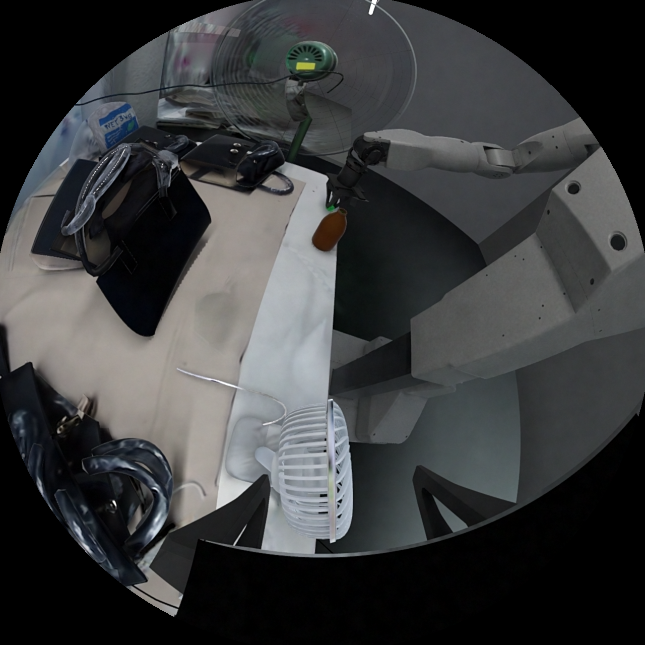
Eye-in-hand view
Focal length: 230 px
Depth to the brown glue bottle seen at x=333, y=222, please. In m, please. -> 0.469 m
i need the depth for the white desk fan seen at x=256, y=440
In m, please. -> 0.300 m
How far is the black handbag seen at x=143, y=232 from me, looking through this camera? In m, please. -> 0.247 m
In this image, is the brown glue bottle seen at x=333, y=222 narrower than 0.1 m? -> Yes
